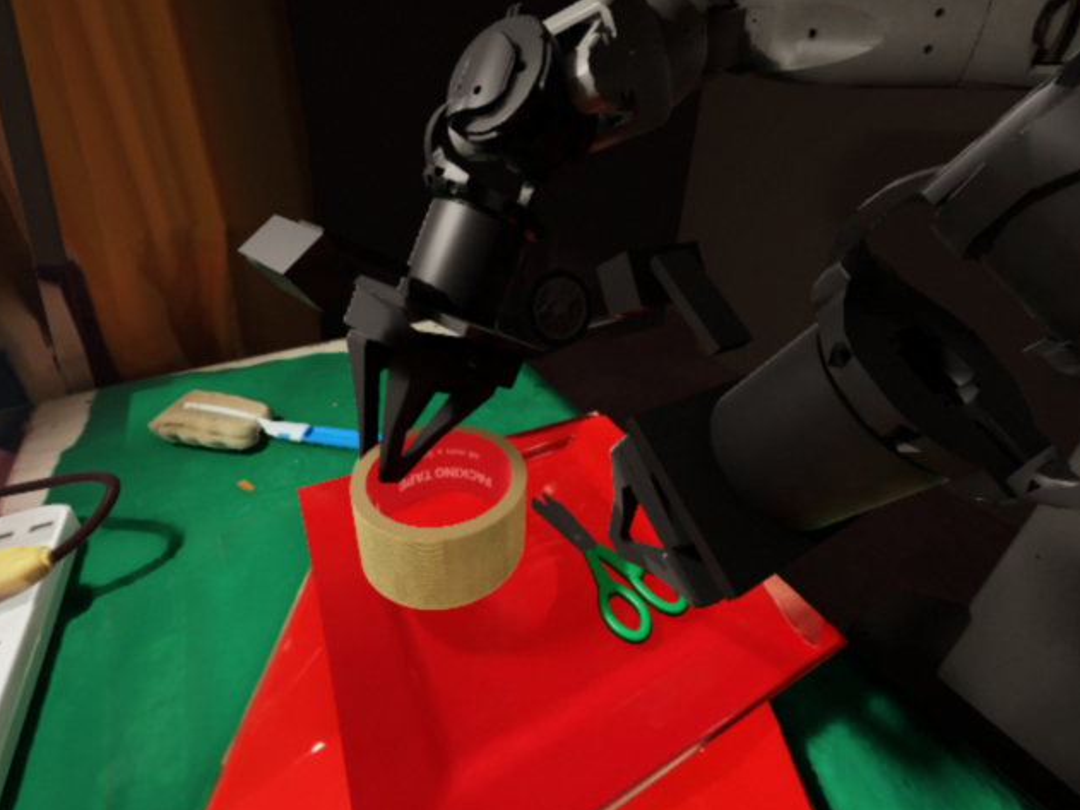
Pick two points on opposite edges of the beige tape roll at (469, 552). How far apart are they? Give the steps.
Actual size ≈ 8.3 cm
Opposite edges: (356, 533), (525, 504)
Size in the image = √((525 - 356)² + (533 - 504)²) = 171 px
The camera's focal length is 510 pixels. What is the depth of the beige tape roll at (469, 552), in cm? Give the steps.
Depth = focal length × actual size / size in the image = 510 × 8.3 / 171 = 24.8 cm
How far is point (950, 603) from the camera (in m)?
1.010
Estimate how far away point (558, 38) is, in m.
0.403
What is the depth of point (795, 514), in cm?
17.0
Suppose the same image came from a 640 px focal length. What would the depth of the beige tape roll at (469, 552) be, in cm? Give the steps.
Depth = focal length × actual size / size in the image = 640 × 8.3 / 171 = 31.1 cm
